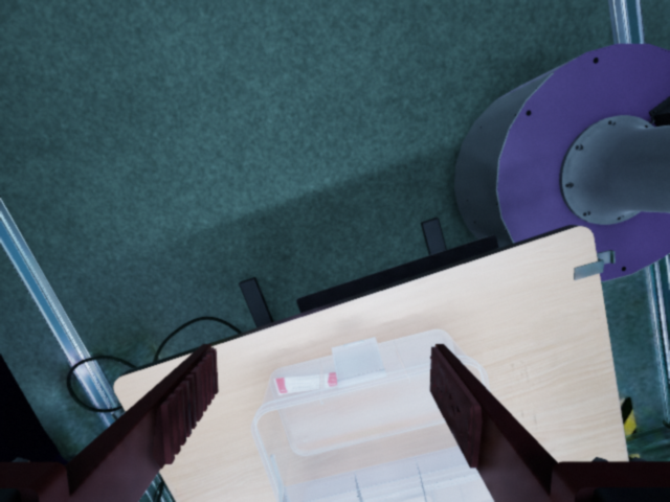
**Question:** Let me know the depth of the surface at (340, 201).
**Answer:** I'd say 106.0 cm.

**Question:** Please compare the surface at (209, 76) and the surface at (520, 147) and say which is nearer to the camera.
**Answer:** The closer one is the surface at (520, 147).

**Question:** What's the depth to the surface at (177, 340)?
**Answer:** It's about 114.2 cm away.

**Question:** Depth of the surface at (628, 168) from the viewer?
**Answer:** Its depth is about 62.5 cm.

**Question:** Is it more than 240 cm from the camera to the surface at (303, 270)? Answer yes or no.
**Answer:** No.

